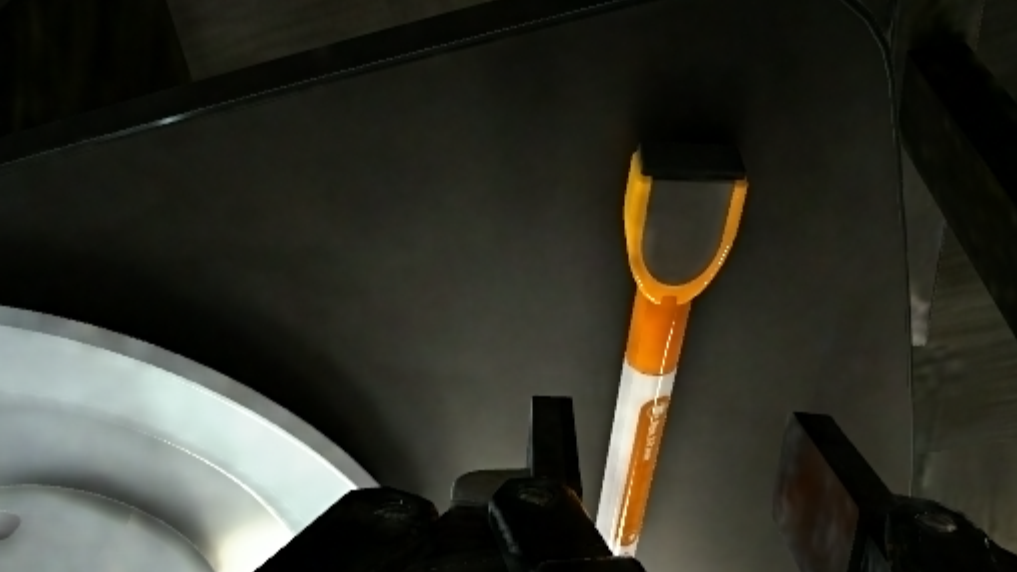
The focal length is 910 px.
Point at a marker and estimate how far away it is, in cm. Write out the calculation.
Location: (627, 465)
Edges: (608, 451), (656, 460)
Apparent size = sqrt((656 - 608)**2 + (460 - 451)**2) = 49 px
Real size ~ 1.0 cm
Depth = focal length * real size / apparent size = 910 * 1.0 / 49 = 18.6 cm
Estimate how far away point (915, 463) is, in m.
1.227
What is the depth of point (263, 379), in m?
0.198
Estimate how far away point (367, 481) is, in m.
0.201
